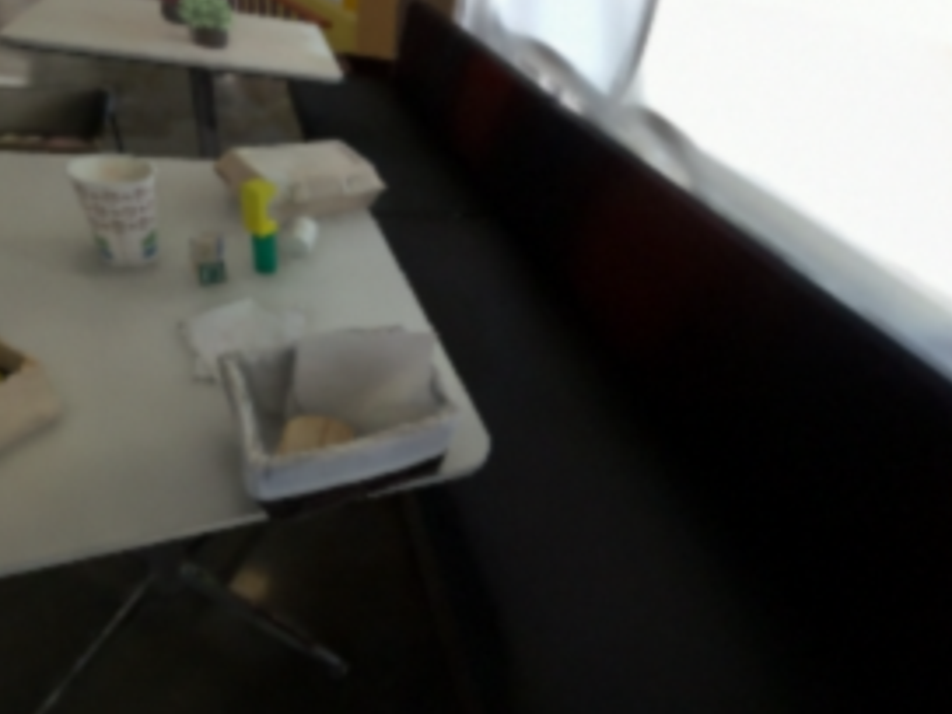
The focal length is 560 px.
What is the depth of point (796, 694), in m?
0.719
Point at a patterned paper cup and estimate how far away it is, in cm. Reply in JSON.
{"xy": [96, 176], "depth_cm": 67.8}
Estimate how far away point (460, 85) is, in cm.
194.4
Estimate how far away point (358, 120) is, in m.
2.108
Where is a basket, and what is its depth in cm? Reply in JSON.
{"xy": [344, 470], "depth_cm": 45.1}
